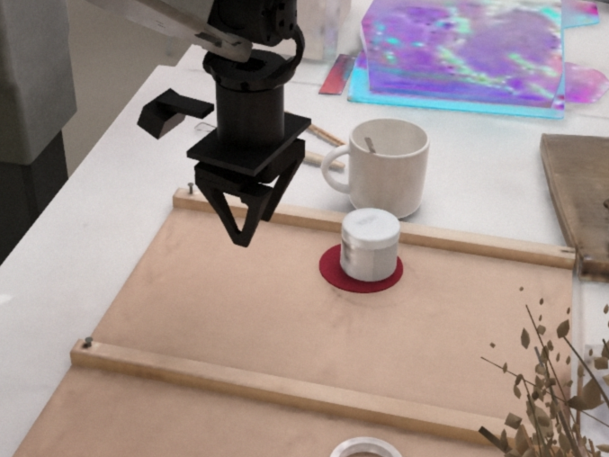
Give me the depth of the red round coaster located at column 333, row 269.
Answer:
The distance from the camera to the red round coaster located at column 333, row 269 is 1.044 meters.
Give me the depth of the white mug located at column 378, row 181.
Answer:
The distance from the camera to the white mug located at column 378, row 181 is 1.097 meters.
Give me the depth of the small silver jar located at column 385, row 265.
Answer:
The distance from the camera to the small silver jar located at column 385, row 265 is 1.020 meters.
Give me the depth of the surface at column 237, row 344.
Answer:
The distance from the camera to the surface at column 237, row 344 is 0.946 meters.
Give me the depth of the surface at column 138, row 336.
Answer:
The distance from the camera to the surface at column 138, row 336 is 0.954 meters.
Give me the depth of the surface at column 387, row 221.
Answer:
The distance from the camera to the surface at column 387, row 221 is 1.024 meters.
Is the surface at column 270, row 75 in front of the surface at column 583, row 179, as seen from the camera?
Answer:
Yes.
